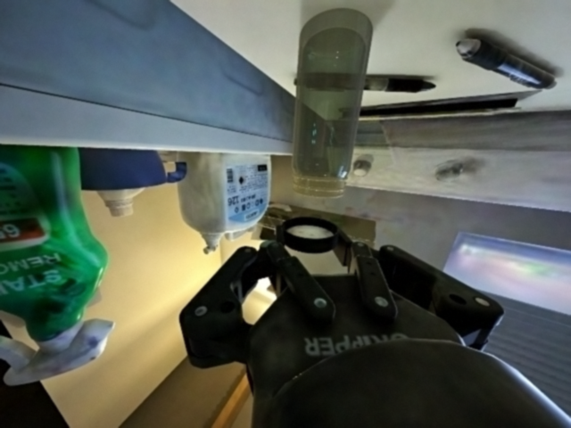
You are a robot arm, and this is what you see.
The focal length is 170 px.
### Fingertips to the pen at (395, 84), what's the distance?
0.172 m

